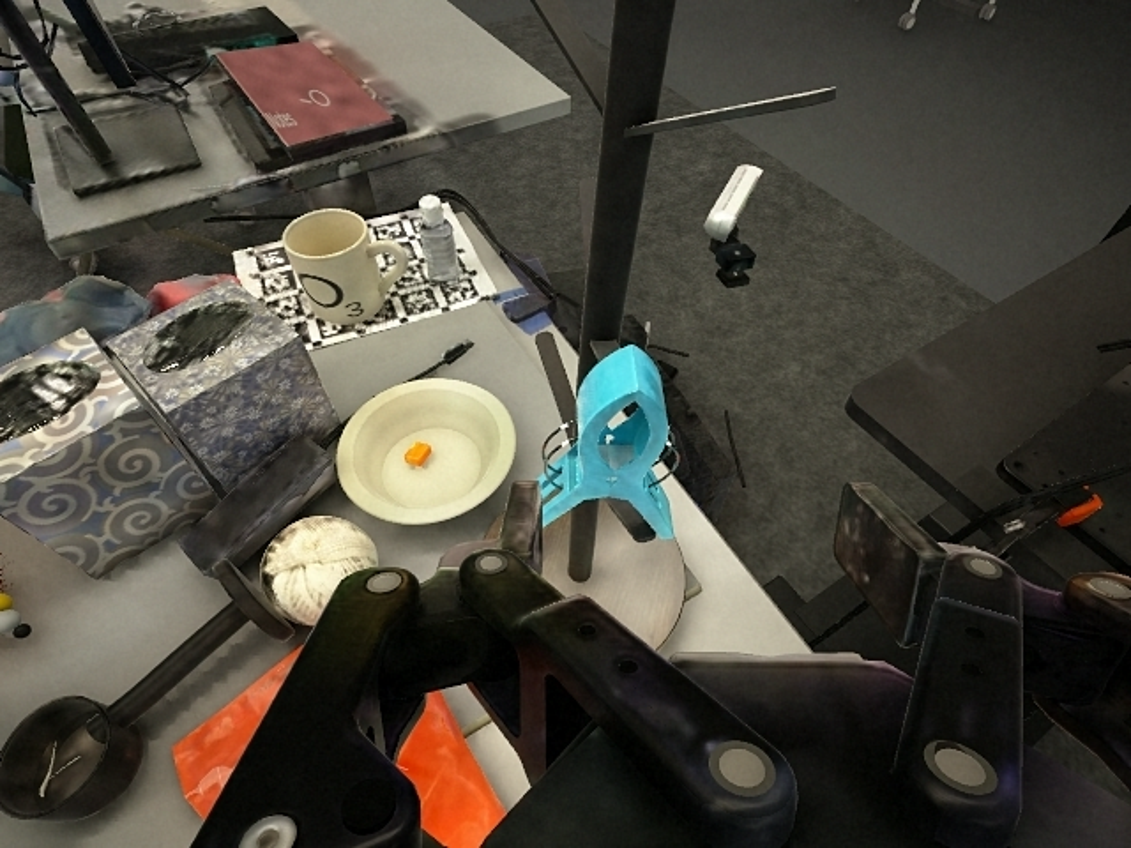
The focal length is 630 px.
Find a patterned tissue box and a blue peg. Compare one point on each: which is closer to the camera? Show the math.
Patterned tissue box: pixel (99, 453), depth ≈ 45.8 cm
Blue peg: pixel (631, 481), depth ≈ 26.7 cm
Compare the depths: 26.7 < 45.8
Closer: blue peg
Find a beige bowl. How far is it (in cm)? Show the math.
Pixel: (433, 495)
Edges: (337, 451), (515, 451)
Apparent span = 515 − 337 = 178 px
Actual span ≈ 15.5 cm
Depth = focal length × actual span ÷ apparent span = 630 × 15.5 ÷ 178 = 54.9 cm
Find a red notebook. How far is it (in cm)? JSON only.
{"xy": [281, 92], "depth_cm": 96.0}
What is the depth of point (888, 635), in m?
1.164
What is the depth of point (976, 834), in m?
0.066
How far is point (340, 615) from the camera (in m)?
0.101
